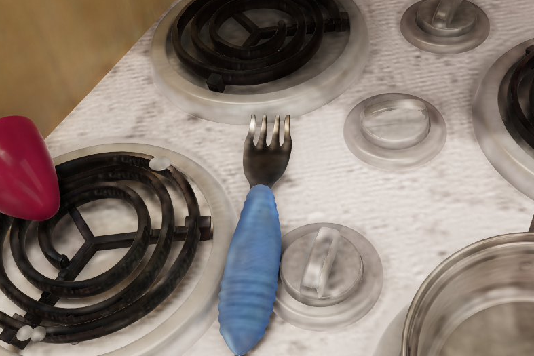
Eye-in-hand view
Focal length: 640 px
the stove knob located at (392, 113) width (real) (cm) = 3.5
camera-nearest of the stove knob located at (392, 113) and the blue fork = blue fork
